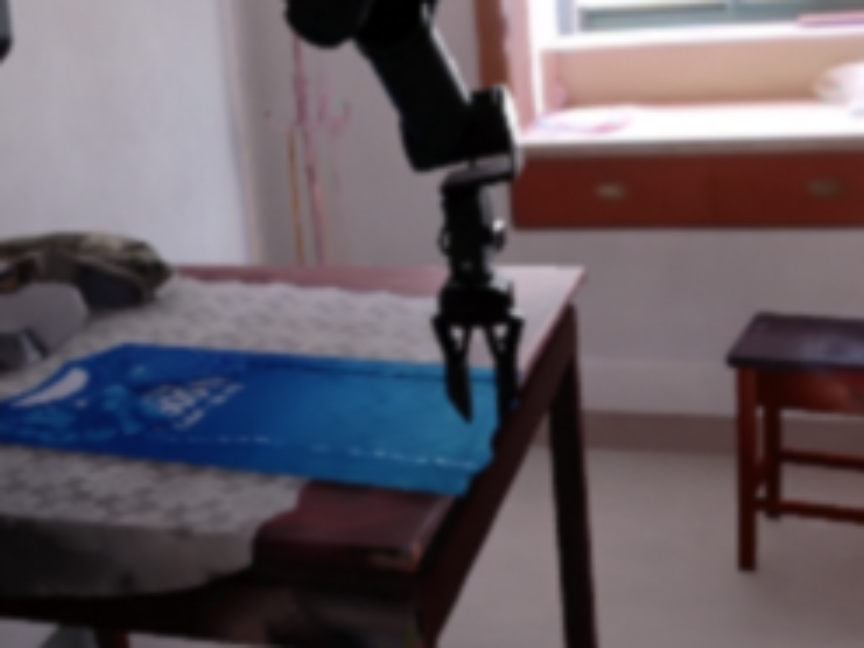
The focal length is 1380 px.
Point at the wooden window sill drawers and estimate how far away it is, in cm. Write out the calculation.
Position in the image: (669, 197)
Edges: (851, 147), (852, 226)
Size in the image = √((852 - 851)² + (226 - 147)²) = 79 px
Real size ≈ 18.6 cm
Depth = focal length · real size / size in the image = 1380 · 18.6 / 79 = 324.9 cm
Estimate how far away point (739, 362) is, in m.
2.758
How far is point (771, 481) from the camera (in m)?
3.042
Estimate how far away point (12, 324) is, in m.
2.086
